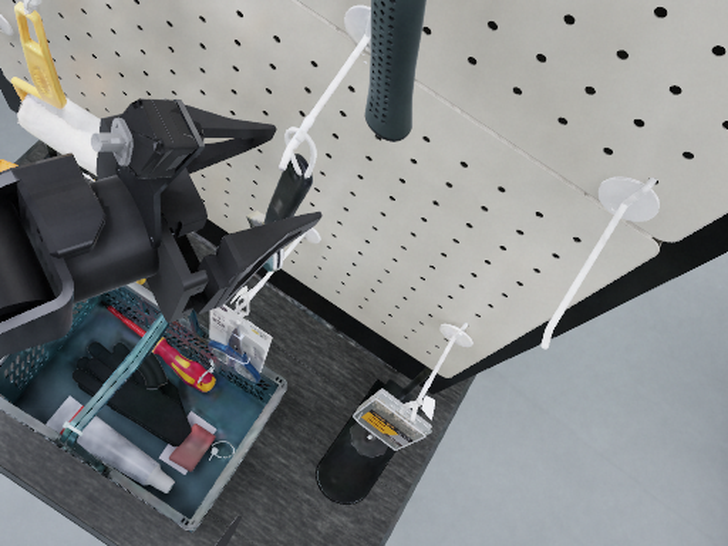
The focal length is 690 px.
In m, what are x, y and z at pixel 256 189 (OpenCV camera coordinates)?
(-0.100, -0.077, 0.643)

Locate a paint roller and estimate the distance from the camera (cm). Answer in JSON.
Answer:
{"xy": [54, 122], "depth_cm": 50.2}

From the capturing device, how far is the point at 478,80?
0.379 m

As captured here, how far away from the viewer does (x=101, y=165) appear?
39.0 centimetres

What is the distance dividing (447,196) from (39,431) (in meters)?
0.559

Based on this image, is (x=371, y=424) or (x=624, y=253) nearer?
(x=624, y=253)

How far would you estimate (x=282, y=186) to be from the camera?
423 millimetres

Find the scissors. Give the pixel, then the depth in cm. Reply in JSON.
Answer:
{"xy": [246, 351], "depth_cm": 77.4}

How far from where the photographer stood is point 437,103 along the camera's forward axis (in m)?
0.411

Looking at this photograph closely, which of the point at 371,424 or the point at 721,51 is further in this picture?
the point at 371,424

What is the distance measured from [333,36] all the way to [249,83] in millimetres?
111

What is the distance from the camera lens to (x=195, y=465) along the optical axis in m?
0.912

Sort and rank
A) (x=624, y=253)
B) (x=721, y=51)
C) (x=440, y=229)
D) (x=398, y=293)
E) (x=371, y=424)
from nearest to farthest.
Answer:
(x=721, y=51)
(x=624, y=253)
(x=440, y=229)
(x=398, y=293)
(x=371, y=424)

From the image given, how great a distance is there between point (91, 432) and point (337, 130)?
60.6cm

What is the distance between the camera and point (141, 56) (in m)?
0.561

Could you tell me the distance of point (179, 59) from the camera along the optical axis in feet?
1.742

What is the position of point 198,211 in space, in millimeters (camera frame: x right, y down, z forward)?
(-85, -32, 354)

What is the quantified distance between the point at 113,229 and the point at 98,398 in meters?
0.408

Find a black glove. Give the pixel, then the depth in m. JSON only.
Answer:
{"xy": [132, 400], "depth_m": 0.923}

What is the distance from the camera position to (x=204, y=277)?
0.346 metres
